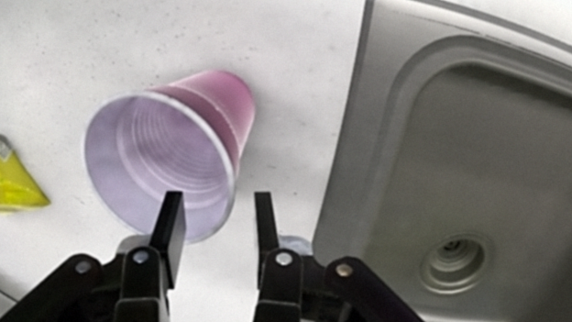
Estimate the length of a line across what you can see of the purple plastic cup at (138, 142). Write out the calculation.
True size ≈ 8.7 cm
Edge pixels: (82, 129), (239, 166)
Size in pixels = sqrt((239 - 82)^2 + (166 - 129)^2) = 161 px
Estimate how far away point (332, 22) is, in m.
0.236
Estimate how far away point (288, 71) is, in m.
0.260
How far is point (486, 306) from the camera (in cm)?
44.7
